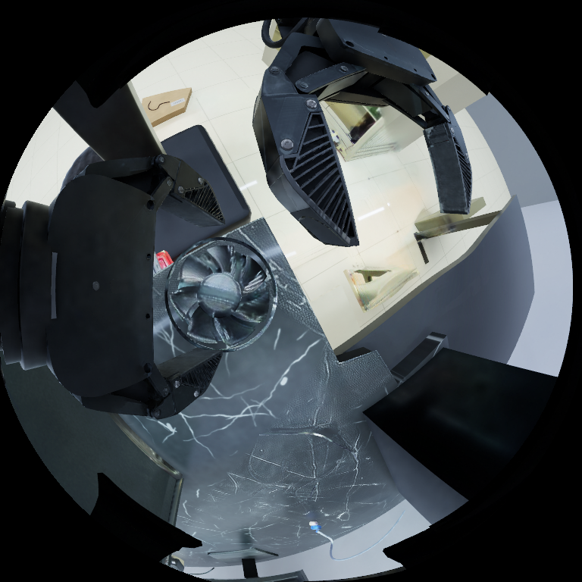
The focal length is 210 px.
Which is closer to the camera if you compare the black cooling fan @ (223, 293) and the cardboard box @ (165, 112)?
the black cooling fan
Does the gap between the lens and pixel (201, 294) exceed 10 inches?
no
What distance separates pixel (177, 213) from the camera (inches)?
5.1 inches
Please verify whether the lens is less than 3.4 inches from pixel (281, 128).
yes
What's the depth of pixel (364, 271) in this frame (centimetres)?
84.8 centimetres
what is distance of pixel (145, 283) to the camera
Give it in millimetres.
69 millimetres
